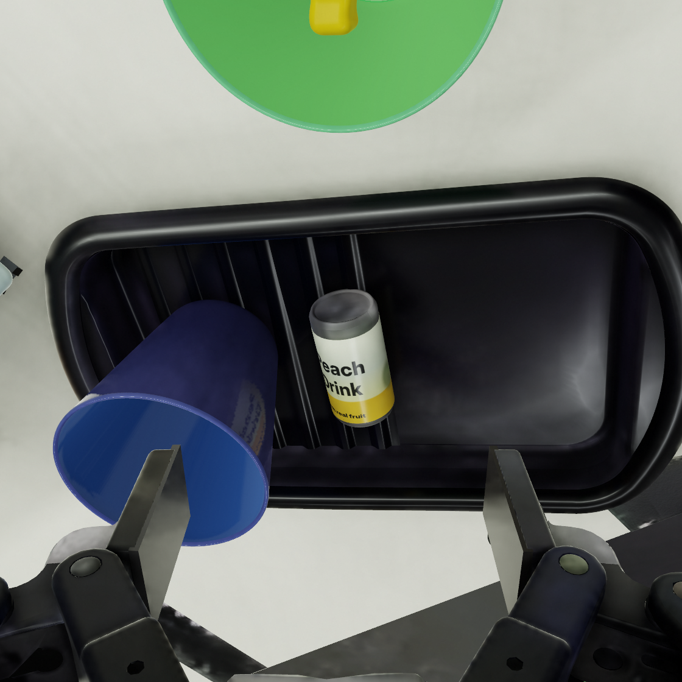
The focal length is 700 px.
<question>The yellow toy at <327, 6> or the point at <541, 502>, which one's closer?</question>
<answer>the yellow toy at <327, 6></answer>
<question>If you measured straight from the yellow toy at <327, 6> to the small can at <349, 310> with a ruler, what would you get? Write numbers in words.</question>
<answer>eleven centimetres</answer>
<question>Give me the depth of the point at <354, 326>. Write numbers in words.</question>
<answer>twenty-seven centimetres</answer>
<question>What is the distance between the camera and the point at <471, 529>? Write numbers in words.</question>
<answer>thirty-six centimetres</answer>
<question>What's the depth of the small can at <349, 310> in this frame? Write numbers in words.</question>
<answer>twenty-seven centimetres</answer>
